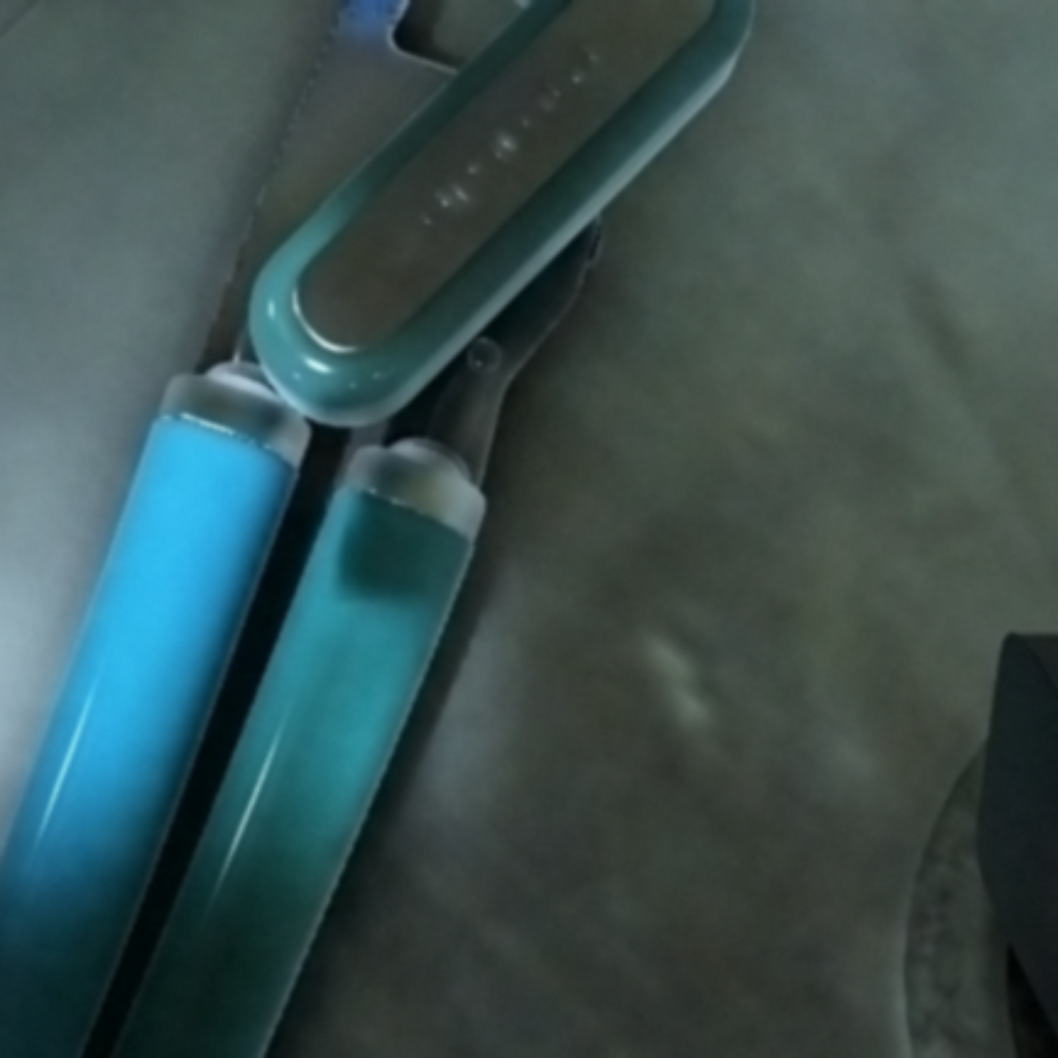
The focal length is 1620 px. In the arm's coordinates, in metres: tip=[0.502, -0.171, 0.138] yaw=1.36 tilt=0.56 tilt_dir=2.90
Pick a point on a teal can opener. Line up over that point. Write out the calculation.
Teal can opener: pixel (439, 194)
Where the gripper would land: (459, 741)
Error right in the image ≈ -0.004 m
Error up in the image ≈ 0.070 m
Image right, in the arm's axes = (cos(yaw), sin(yaw)) = (cos(1.36), sin(1.36)) = (0.209, 0.978)
Image up, in the arm's axes = (-sin(yaw), cos(yaw)) = (-0.978, 0.209)
Move = error right · image right + error up · image up = -0.004 · (0.209, 0.978) + 0.070 · (-0.978, 0.209) = (-0.069, 0.011) m
New position = tip + move = (0.502, -0.171) + (-0.069, 0.011) = (0.433, -0.160) m
Distance to move = √((-0.069)² + 0.011²) = 0.070 m
Lined up already (within 0.02 m)? 0.070 ≥ 0.02, so no
